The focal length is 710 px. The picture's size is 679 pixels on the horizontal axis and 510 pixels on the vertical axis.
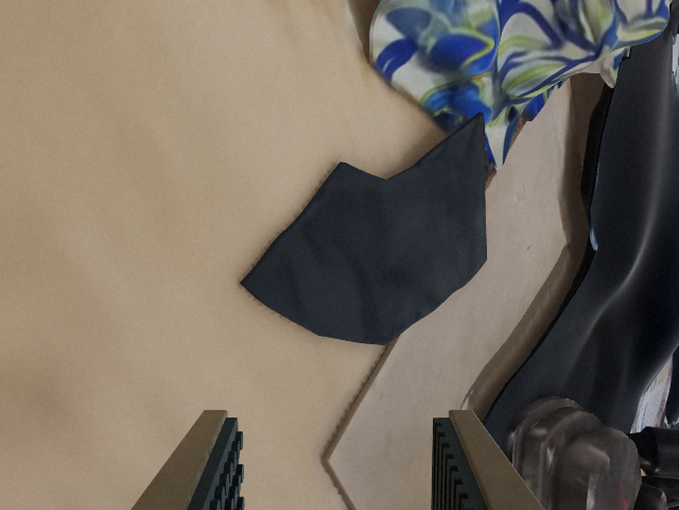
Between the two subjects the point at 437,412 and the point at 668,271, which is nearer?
the point at 437,412

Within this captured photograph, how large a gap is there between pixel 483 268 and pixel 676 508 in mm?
542

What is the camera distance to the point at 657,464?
510mm

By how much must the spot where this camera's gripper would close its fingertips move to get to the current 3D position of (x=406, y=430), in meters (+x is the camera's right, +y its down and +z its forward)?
(0.031, 0.042, 0.196)

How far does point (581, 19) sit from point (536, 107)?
0.073m

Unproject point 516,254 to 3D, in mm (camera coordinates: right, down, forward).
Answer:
(101, 0, 406)

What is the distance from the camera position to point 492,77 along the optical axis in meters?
0.314

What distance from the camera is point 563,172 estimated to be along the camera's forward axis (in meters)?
0.457

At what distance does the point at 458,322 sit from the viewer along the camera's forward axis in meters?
0.353

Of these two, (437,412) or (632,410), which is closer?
(437,412)

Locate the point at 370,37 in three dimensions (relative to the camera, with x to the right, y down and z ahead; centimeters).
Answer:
(1.1, -7.8, 25.7)

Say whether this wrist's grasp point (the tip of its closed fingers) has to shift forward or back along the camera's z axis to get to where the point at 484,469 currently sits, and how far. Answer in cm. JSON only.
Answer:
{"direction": "back", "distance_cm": 2.3}

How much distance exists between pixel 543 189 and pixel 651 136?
14.5 centimetres

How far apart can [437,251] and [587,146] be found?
20.8 cm

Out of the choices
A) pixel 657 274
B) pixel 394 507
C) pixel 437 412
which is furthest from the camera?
pixel 657 274

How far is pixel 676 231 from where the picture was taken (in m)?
0.625

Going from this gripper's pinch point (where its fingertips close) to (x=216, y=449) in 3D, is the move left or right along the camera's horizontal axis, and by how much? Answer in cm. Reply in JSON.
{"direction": "left", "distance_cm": 1.9}

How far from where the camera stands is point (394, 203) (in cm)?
28.3

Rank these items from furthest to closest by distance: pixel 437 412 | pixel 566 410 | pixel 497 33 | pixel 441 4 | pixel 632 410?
pixel 632 410 → pixel 566 410 → pixel 437 412 → pixel 497 33 → pixel 441 4

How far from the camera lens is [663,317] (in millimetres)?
644

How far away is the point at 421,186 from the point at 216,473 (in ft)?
0.675

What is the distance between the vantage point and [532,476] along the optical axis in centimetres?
41.1

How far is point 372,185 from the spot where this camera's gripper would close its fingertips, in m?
0.158

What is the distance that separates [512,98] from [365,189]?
0.412ft

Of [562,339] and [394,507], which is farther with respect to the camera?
[562,339]

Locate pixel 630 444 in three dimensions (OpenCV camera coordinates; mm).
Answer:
(199, 130, 488)

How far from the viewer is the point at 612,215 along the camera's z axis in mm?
481
